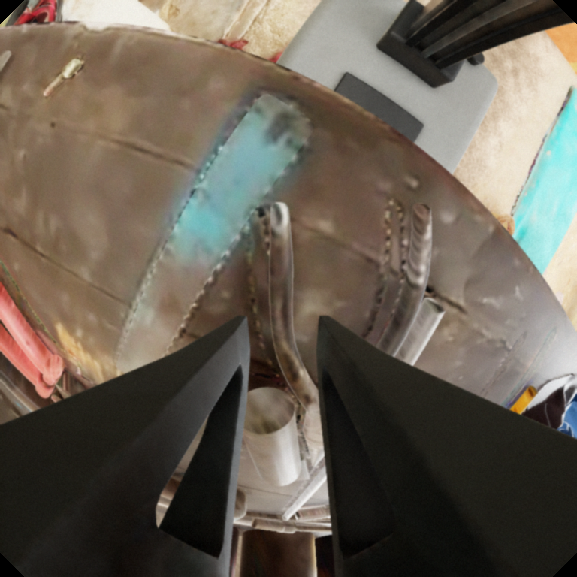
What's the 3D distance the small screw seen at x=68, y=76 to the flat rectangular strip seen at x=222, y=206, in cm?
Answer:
8.0 cm
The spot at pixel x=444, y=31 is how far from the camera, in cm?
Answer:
23.0 cm
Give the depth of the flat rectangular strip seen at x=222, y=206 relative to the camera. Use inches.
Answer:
3.0 in
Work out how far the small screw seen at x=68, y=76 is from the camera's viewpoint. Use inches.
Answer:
2.0 in
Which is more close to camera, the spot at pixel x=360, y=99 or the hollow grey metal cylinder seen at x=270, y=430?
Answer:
the hollow grey metal cylinder seen at x=270, y=430
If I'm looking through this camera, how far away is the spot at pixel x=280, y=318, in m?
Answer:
0.085 m
